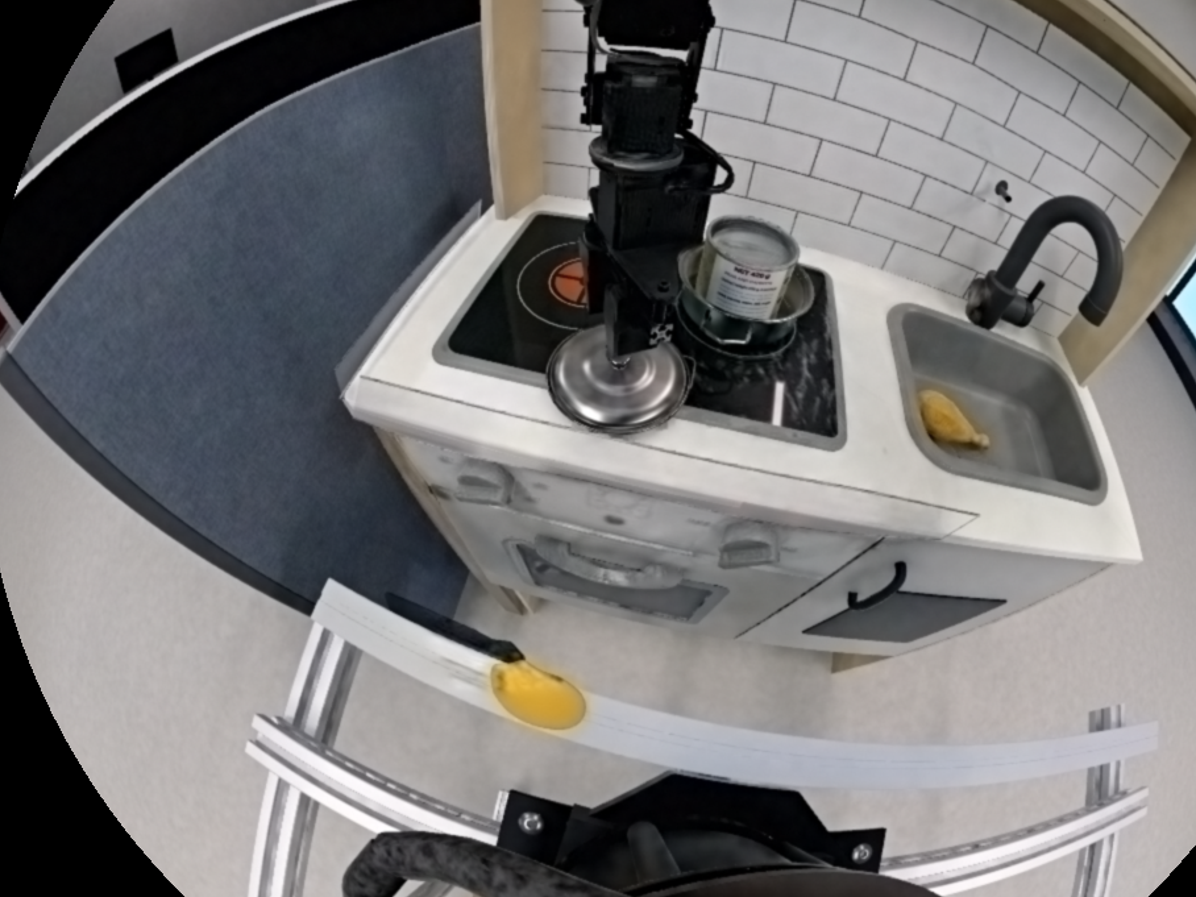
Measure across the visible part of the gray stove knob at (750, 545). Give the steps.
Real span ≈ 3.9 cm
Endpoints: (719, 545), (779, 545)
Apparent span = 779 - 719 = 60 px
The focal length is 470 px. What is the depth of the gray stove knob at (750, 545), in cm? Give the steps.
Distance from the camera = focal length × real span / apparent span = 470 × 3.9 / 60 = 30.6 cm
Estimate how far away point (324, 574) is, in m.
0.421
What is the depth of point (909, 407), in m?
0.310
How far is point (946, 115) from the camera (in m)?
0.287
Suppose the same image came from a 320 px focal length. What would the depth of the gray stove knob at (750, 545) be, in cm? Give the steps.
Distance from the camera = focal length × real span / apparent span = 320 × 3.9 / 60 = 20.8 cm
